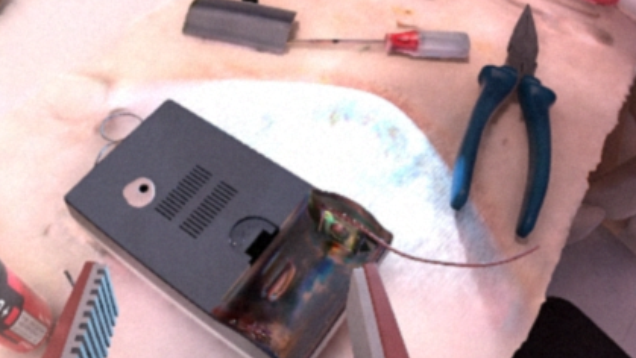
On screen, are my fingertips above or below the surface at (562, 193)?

below

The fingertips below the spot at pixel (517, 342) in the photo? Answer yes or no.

no

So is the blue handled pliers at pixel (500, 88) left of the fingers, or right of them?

right

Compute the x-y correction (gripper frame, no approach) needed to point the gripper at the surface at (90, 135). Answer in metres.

left by 0.086 m, down by 0.023 m

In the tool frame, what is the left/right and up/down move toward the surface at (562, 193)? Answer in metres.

right by 0.184 m, down by 0.038 m

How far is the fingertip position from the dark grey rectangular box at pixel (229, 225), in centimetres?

approx. 6.4 cm

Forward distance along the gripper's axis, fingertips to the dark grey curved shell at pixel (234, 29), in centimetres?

approx. 20.7 cm

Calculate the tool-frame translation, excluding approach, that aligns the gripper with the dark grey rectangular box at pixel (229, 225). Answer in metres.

left by 0.003 m, down by 0.022 m

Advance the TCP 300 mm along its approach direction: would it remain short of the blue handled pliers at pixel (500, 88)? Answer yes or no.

no

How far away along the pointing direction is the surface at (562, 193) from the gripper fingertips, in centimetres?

approx. 10.2 cm

